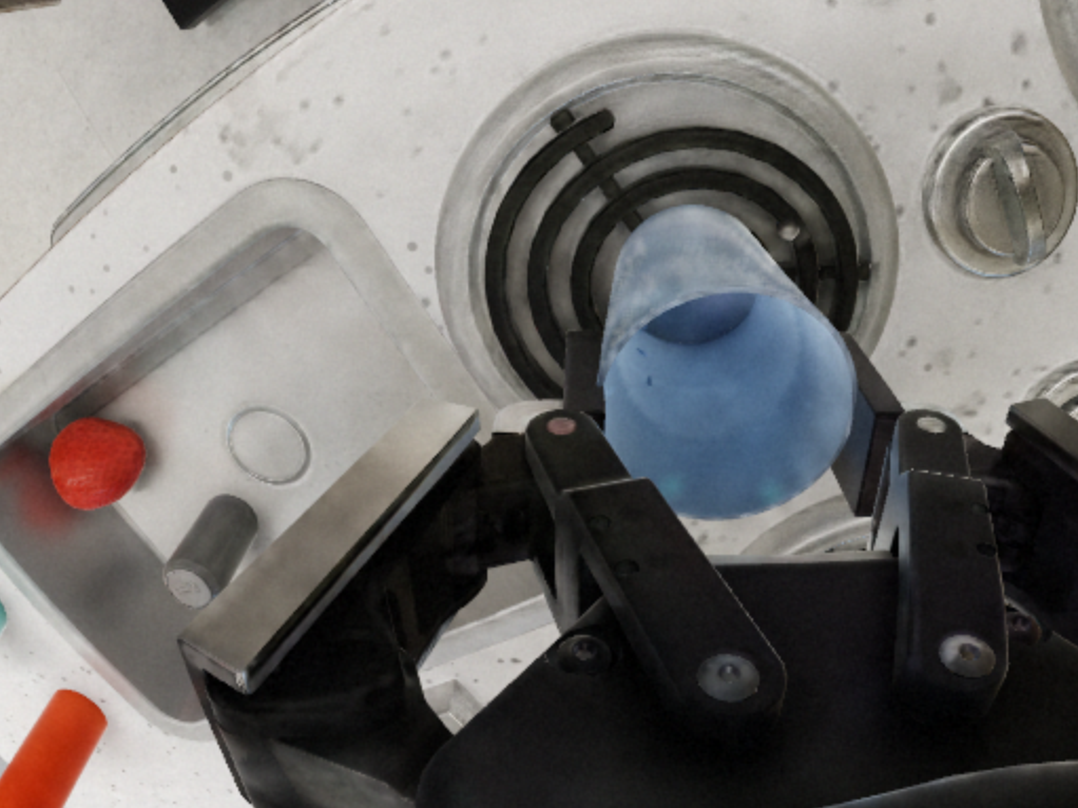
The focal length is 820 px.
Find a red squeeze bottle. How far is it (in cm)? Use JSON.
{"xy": [15, 806], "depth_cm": 26.6}
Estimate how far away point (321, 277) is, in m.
0.310
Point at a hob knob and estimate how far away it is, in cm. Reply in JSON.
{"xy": [1026, 186], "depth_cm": 19.7}
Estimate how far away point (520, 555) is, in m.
0.128
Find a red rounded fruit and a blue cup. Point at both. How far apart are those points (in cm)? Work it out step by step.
Red rounded fruit: pixel (108, 465), depth ≈ 32.1 cm
Blue cup: pixel (728, 366), depth ≈ 19.3 cm
Offset across the image ≈ 24.6 cm
Depth offset = 32.1 - 19.3 = 12.8 cm
Total distance = sqrt(offset across the image^2 + depth offset^2) = sqrt(24.6^2 + 12.8^2) = 27.7 cm
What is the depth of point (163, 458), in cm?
35.1
